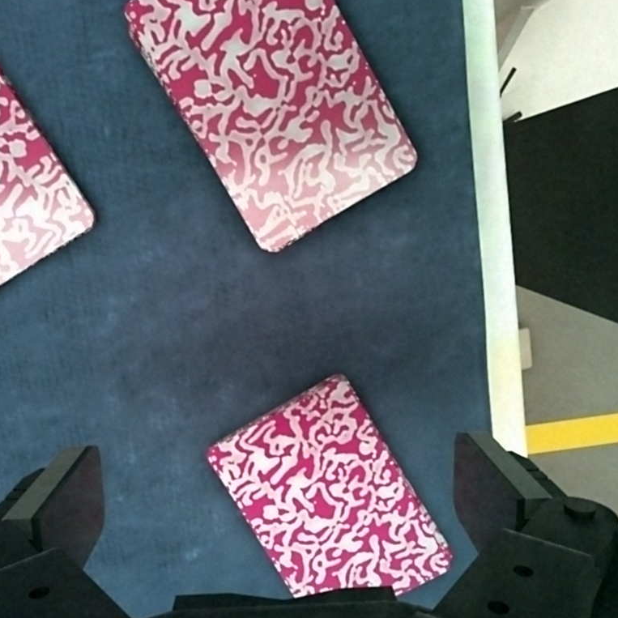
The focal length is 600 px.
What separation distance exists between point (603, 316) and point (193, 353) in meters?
0.30

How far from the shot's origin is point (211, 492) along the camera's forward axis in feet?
0.74

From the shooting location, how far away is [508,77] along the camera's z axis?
0.79m

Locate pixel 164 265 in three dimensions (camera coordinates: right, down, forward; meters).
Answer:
(-0.050, -0.015, 0.210)

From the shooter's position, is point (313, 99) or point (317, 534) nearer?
point (313, 99)

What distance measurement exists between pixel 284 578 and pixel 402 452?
0.07 m

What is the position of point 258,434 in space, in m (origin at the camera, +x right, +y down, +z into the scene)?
(-0.018, 0.045, 0.217)

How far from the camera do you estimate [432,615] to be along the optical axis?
6.9 cm

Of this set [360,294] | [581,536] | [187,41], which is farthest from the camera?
[360,294]

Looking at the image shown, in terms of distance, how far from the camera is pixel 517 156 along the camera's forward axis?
508 mm

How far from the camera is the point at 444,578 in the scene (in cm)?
23.6

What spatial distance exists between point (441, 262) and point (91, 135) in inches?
4.98

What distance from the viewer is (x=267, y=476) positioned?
22.0 centimetres

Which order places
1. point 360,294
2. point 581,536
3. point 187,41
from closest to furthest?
1. point 581,536
2. point 187,41
3. point 360,294

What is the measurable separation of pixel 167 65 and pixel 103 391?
11.4cm

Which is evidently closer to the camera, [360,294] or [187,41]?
[187,41]

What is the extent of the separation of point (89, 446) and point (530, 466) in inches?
3.89

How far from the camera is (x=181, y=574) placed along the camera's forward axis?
23.2 cm

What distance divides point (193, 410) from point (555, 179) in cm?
34.0

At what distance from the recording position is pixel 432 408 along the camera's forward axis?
0.733 ft

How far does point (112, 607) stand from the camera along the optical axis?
0.07 metres

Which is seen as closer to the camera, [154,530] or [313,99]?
[313,99]

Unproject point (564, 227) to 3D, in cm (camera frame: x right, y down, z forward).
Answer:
(18.3, -5.9, 43.9)
